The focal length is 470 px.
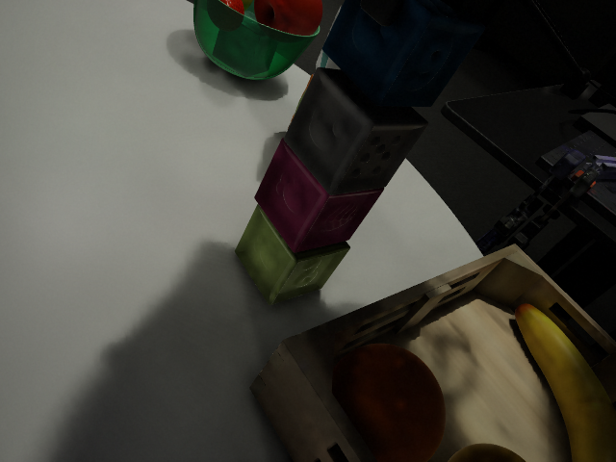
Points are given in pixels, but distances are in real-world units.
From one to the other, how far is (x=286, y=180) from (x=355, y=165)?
0.176 ft

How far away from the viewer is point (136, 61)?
1.655 ft

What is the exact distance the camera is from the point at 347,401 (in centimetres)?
24.9

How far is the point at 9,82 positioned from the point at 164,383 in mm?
297

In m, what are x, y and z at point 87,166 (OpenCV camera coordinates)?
(-0.171, -0.050, 0.365)

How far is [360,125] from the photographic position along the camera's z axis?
0.258m

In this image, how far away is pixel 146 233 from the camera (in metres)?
0.343

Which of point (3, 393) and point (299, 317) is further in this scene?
point (299, 317)

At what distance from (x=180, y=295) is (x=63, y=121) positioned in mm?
191

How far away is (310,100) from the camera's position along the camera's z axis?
0.923 ft

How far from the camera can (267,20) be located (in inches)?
20.91

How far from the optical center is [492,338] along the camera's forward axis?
419 millimetres

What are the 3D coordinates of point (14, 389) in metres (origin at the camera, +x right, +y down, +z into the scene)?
(-0.146, 0.079, 0.236)

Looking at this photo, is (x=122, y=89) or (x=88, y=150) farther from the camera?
(x=122, y=89)

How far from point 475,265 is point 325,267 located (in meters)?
0.136

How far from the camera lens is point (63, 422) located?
23.5 cm
